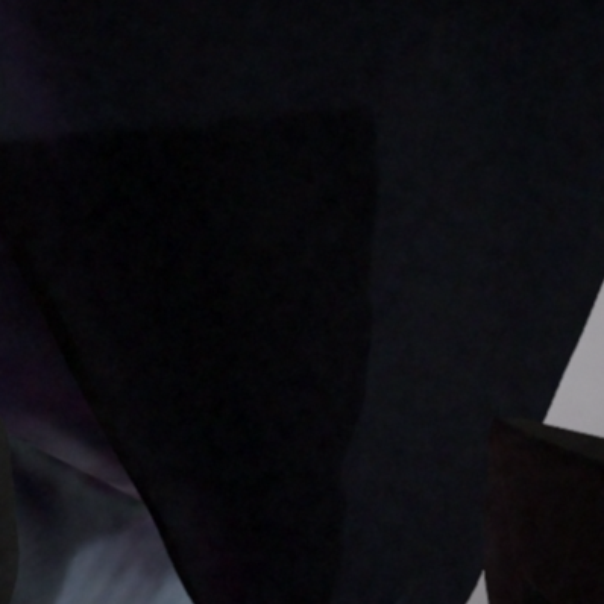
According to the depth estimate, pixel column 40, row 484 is 140 mm from the camera.
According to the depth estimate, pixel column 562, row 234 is 152 mm from the camera.
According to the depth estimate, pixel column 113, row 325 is 82 mm from the camera.
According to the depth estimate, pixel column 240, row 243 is 87 mm from the camera.
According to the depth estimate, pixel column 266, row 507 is 112 mm from the camera.
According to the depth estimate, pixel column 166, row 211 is 79 mm from the camera.
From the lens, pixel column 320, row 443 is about 114 mm away.
